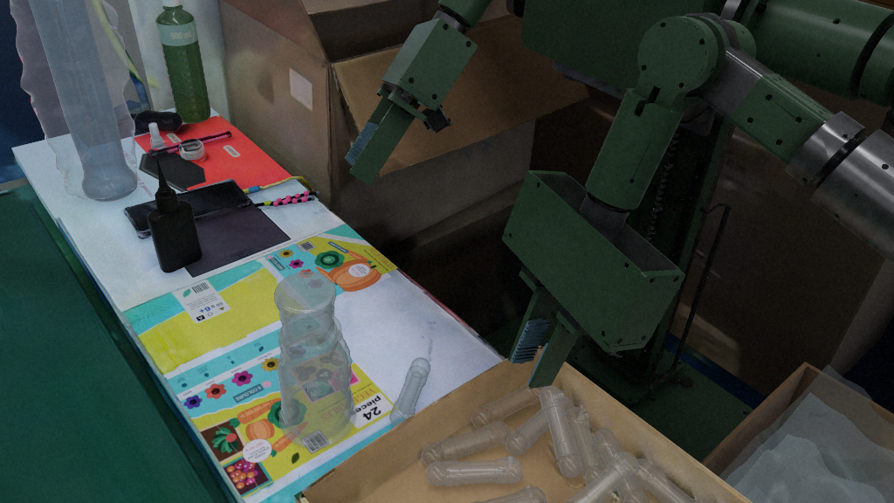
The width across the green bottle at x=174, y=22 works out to 0.06 m.
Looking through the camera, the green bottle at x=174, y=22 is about 1.16 m away.
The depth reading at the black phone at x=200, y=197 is 1.07 m.
